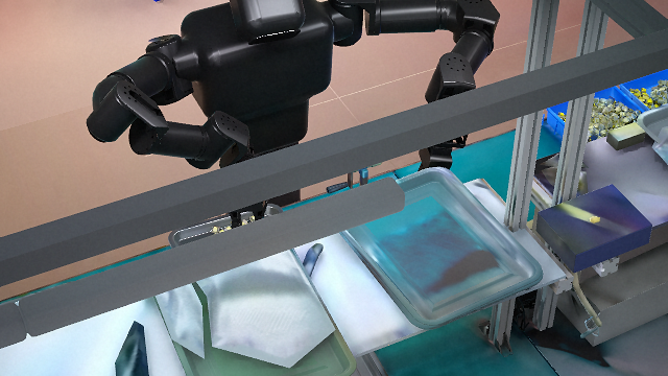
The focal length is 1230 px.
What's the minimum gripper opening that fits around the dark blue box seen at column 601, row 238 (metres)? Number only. 0.19
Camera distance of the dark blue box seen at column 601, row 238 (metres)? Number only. 2.42
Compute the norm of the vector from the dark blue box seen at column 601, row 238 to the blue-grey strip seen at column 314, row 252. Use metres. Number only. 0.56
